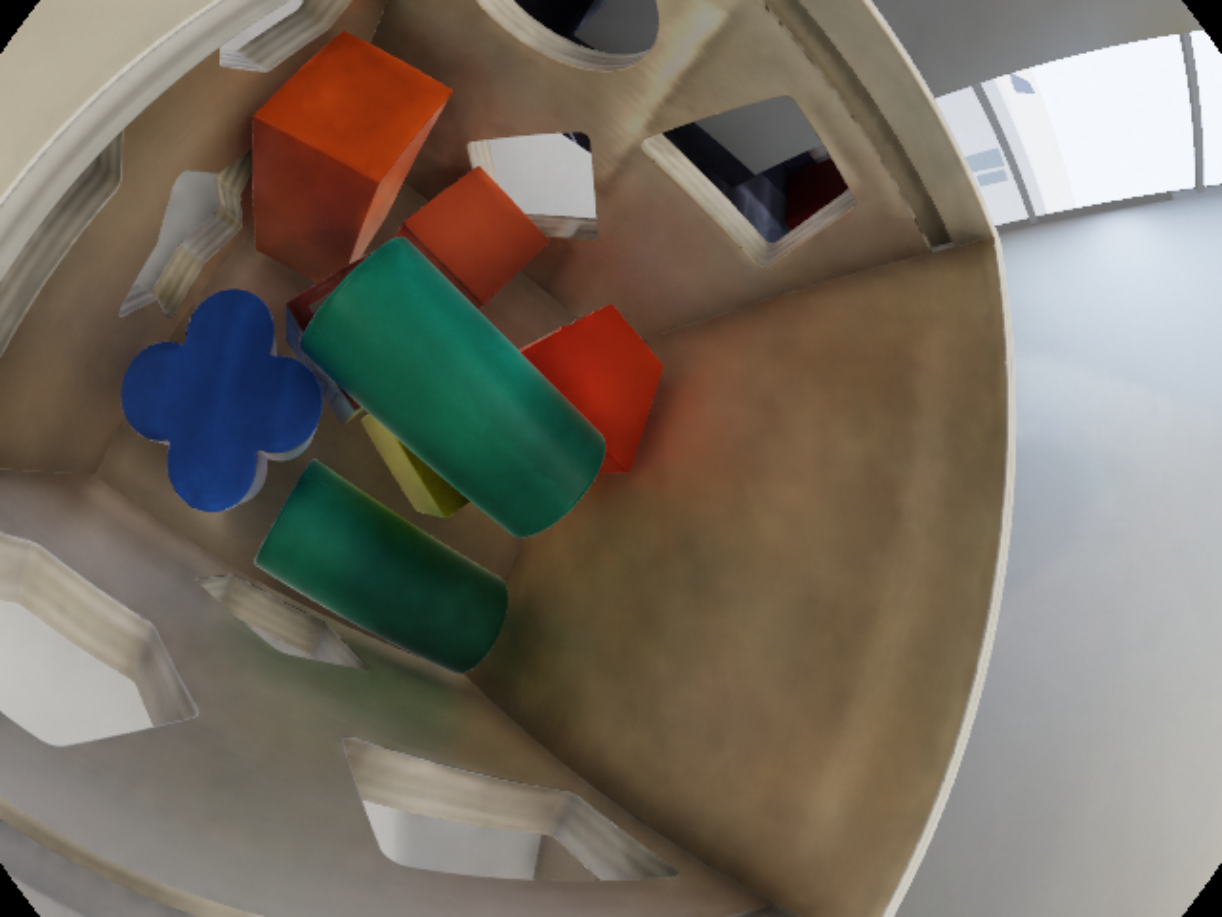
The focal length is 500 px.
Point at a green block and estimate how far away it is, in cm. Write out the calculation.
Position in the image: (503, 432)
Endpoints: (404, 446), (509, 342)
Size in the image = sqrt((509 - 404)**2 + (446 - 342)**2) = 148 px
Actual size ~ 2.8 cm
Depth = focal length * actual size / size in the image = 500 * 2.8 / 148 = 9.5 cm
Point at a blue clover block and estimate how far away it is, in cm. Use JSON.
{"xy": [180, 392], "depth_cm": 6.8}
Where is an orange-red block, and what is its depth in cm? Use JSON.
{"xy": [306, 193], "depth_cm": 7.8}
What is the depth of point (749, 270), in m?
0.117
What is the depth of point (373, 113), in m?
0.071
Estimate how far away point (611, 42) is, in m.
0.984
